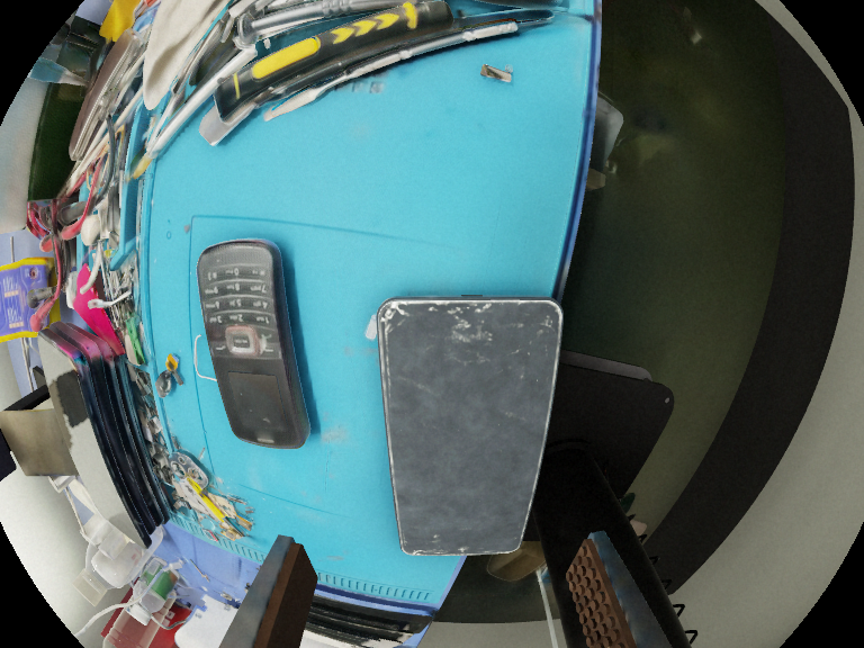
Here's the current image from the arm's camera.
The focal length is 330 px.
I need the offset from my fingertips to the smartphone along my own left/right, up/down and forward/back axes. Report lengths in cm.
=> The fingertips will meet the smartphone after a gripper-frame move of 1.0 cm right, 1.6 cm up and 5.9 cm forward.
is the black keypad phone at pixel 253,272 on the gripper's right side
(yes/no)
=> no
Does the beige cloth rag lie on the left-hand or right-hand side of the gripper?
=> In the photo, the beige cloth rag is found to the left of the gripper.
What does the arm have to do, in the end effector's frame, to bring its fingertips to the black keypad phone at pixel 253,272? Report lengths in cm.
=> Measured from the fingertips in the end effector's frame, the black keypad phone at pixel 253,272 lies 7.6 cm left, 7.2 cm up and 5.8 cm forward.
